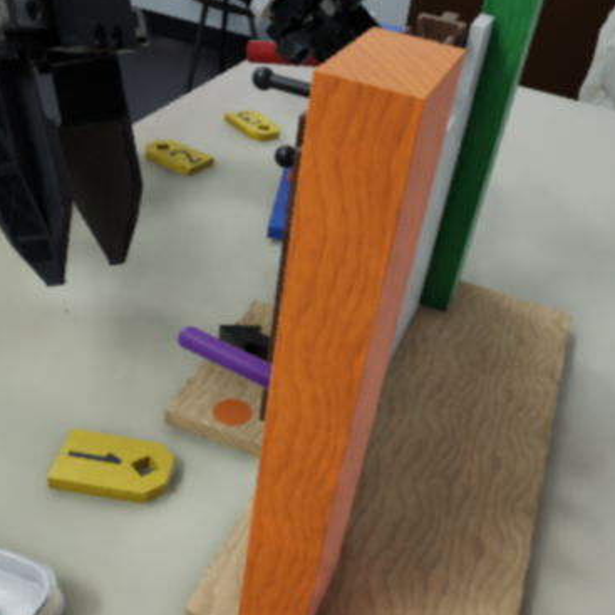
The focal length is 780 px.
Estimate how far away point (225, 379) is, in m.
0.451
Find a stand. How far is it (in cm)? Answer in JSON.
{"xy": [414, 516], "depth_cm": 38.8}
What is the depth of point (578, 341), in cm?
56.3
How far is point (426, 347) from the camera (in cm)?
50.4
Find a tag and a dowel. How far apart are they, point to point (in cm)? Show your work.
Tag: pixel (113, 465), depth ≈ 39.5 cm
Dowel: pixel (208, 342), depth ≈ 27.5 cm
Offset across the image ≈ 8.9 cm
Depth offset = 39.5 − 27.5 = 12.0 cm
Straight-line distance = √(offset across the image² + depth offset²) = √(8.9² + 12.0²) = 14.9 cm
